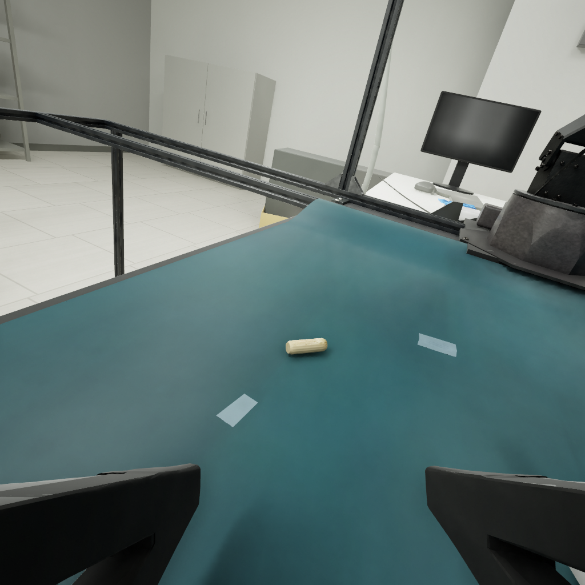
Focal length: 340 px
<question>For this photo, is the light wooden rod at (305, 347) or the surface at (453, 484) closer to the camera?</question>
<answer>The surface at (453, 484).</answer>
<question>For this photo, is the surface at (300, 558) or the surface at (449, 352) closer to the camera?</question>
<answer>The surface at (300, 558).</answer>
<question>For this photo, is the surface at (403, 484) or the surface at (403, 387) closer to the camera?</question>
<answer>The surface at (403, 484).</answer>
